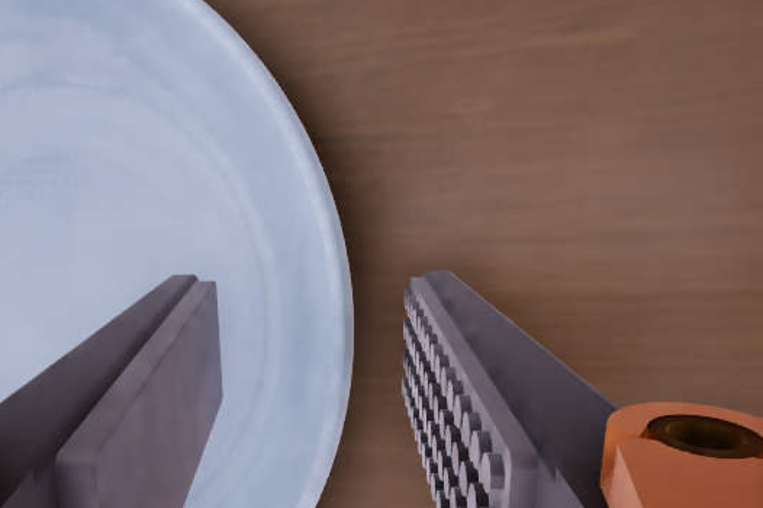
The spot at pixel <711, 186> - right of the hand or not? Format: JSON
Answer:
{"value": true}
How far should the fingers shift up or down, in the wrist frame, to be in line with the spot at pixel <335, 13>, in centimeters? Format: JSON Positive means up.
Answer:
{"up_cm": 5.3}
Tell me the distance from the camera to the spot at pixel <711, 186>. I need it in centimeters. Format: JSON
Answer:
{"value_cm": 11.9}
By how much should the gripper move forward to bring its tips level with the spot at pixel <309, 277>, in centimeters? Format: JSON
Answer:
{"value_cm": 1.9}
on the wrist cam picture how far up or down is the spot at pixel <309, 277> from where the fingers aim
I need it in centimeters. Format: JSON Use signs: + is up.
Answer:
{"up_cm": 0.6}
